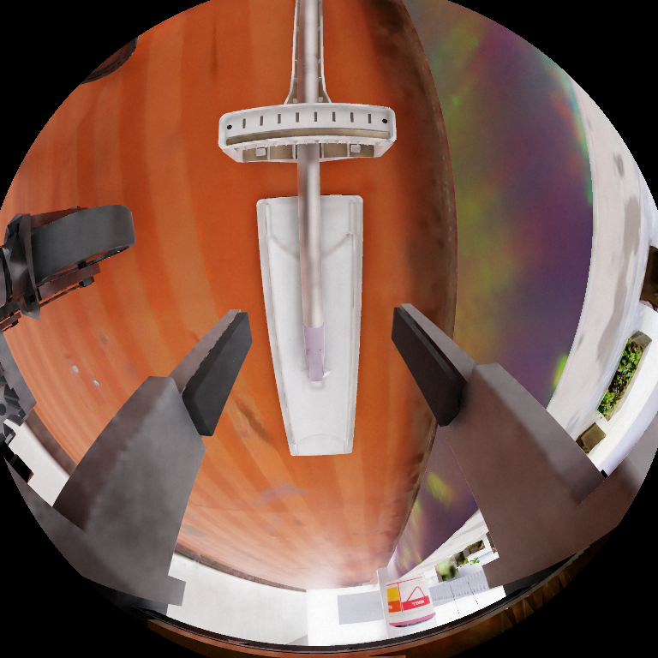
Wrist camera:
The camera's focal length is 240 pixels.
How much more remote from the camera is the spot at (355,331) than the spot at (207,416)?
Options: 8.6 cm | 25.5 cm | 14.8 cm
25.5 cm
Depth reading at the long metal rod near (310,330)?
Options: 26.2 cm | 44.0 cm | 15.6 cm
26.2 cm
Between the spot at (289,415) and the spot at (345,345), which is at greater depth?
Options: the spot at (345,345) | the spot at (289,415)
the spot at (289,415)
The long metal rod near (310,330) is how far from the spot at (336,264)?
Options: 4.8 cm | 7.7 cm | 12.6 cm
7.7 cm
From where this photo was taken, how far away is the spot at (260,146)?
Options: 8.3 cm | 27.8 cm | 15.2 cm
15.2 cm
